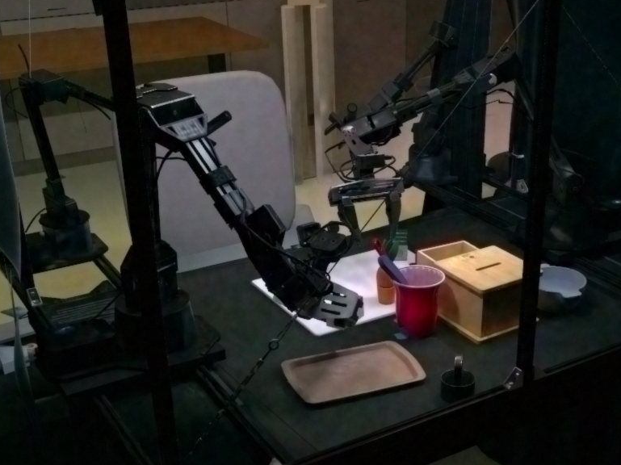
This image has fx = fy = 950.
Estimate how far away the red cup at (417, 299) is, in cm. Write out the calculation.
True size: about 13.5 cm
Edges: (416, 264), (420, 336)
Apparent size = sqrt((420 - 416)^2 + (336 - 264)^2) = 72 px
Distance from the camera = focal length * true size / apparent size = 950 * 13.5 / 72 = 178.1 cm
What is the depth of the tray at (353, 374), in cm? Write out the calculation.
True size: about 22.7 cm
Edges: (289, 384), (416, 360)
Apparent size = sqrt((416 - 289)^2 + (384 - 360)^2) = 129 px
Distance from the camera = focal length * true size / apparent size = 950 * 22.7 / 129 = 167.2 cm
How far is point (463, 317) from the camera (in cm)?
174.9
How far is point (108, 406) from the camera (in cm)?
149.3
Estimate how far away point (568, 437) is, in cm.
234.6
